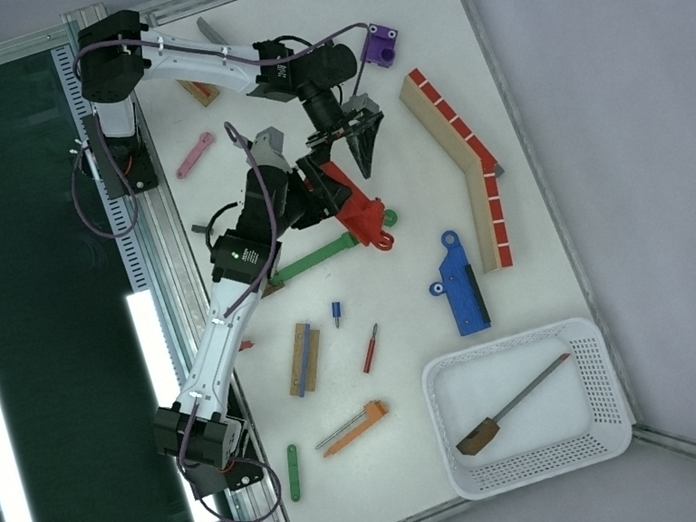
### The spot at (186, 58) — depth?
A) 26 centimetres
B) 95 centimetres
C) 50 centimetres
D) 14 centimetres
B

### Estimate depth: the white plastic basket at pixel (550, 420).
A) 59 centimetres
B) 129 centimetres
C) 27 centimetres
B

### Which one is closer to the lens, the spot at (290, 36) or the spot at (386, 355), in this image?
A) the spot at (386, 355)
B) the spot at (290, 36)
B

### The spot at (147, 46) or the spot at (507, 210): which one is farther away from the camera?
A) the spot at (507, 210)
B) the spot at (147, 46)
A

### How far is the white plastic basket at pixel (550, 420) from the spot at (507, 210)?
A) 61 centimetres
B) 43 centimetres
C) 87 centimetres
B

